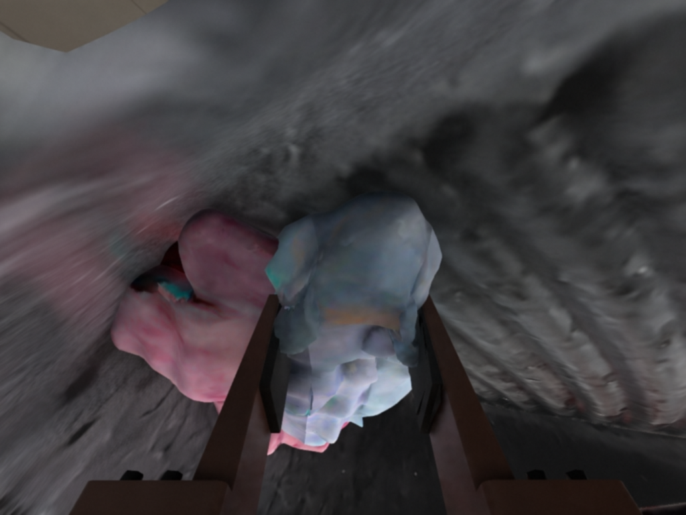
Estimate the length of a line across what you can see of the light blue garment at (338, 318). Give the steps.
Physical size ≈ 4.5 cm
Edge pixels: (274, 326), (417, 310)
Apparent size = √((417 − 274)² + (326 − 310)²) = 144 px
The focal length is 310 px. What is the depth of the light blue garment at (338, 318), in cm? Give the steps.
Depth = focal length × physical size / apparent size = 310 × 4.5 / 144 = 9.7 cm
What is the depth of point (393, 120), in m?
0.07
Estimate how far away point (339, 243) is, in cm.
8.8
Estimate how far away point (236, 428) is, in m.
0.07
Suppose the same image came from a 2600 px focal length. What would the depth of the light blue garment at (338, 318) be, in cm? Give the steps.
Depth = focal length × physical size / apparent size = 2600 × 4.5 / 144 = 81.2 cm
